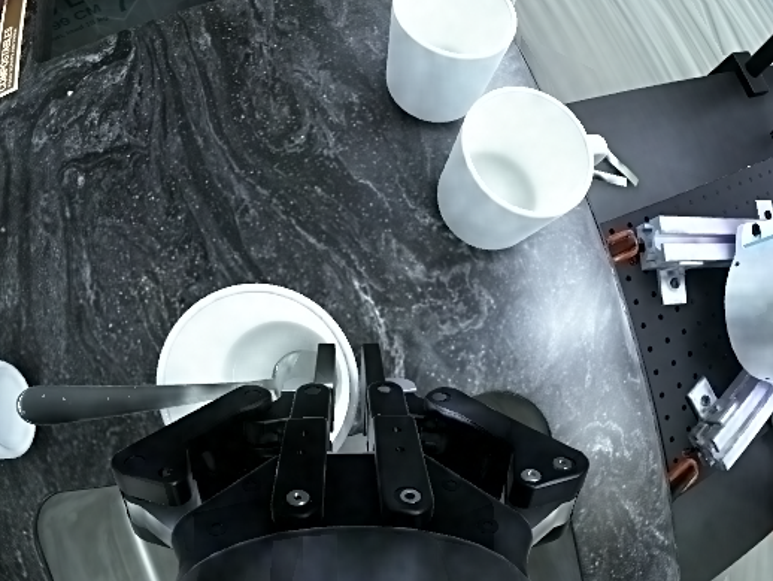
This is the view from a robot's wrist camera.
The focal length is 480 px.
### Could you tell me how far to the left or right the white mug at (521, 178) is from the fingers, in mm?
right: 124 millimetres

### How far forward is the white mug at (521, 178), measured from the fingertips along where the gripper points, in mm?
141 millimetres

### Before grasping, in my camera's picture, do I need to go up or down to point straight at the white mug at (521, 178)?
up

